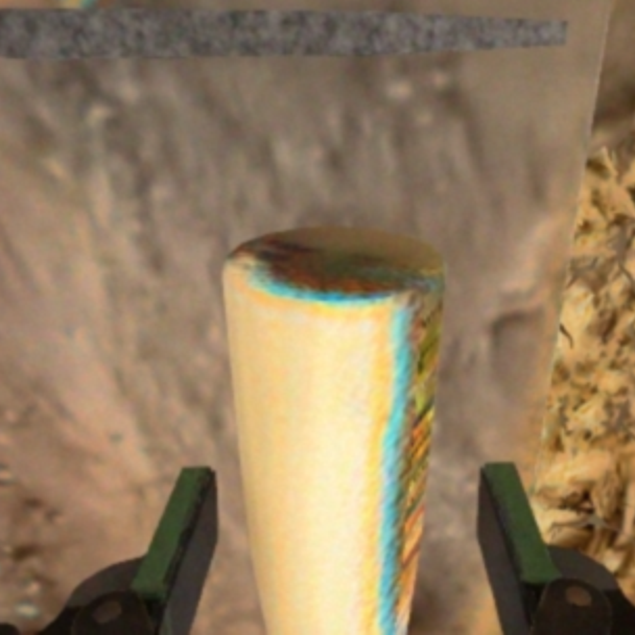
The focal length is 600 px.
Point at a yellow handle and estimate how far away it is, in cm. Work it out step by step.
Position in the image: (306, 483)
Edges: (238, 430), (431, 430)
Size in the image = 431 - 238 = 193 px
Actual size ≈ 4.4 cm
Depth = focal length * actual size / size in the image = 600 * 4.4 / 193 = 13.7 cm
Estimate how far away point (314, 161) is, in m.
0.149
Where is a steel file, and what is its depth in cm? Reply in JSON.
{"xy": [46, 34], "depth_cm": 12.9}
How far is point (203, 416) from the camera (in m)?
0.174
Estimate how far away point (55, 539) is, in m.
0.187
